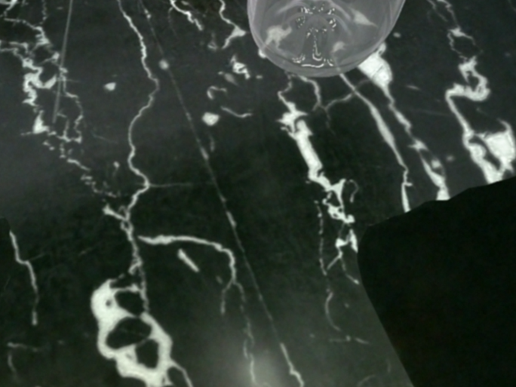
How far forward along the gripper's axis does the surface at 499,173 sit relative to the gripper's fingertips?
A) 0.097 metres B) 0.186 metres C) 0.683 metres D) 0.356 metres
A
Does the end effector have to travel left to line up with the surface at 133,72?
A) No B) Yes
B
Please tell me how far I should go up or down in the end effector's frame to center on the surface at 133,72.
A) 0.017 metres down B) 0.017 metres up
A
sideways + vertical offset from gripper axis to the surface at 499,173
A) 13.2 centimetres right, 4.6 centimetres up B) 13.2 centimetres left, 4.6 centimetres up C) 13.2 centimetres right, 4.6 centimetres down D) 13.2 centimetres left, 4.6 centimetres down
C
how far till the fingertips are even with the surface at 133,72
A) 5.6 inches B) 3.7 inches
A
